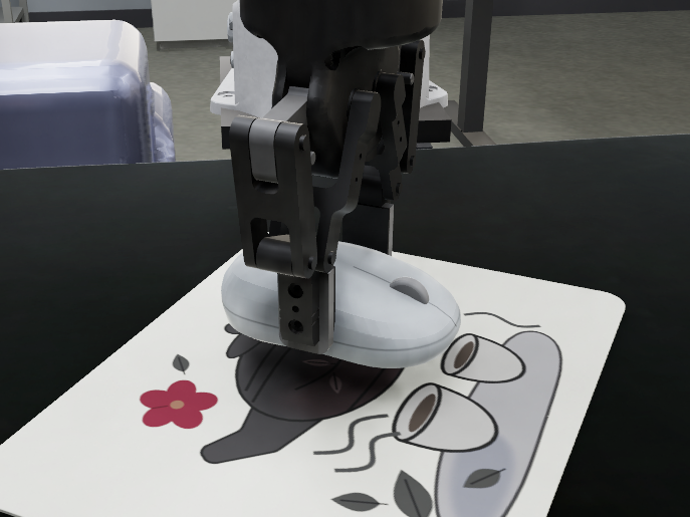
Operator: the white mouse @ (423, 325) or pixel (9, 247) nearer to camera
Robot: the white mouse @ (423, 325)
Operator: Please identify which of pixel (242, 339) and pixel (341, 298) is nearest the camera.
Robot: pixel (341, 298)
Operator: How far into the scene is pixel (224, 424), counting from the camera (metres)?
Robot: about 0.392 m
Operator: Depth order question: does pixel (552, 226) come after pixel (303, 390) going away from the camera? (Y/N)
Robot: Y
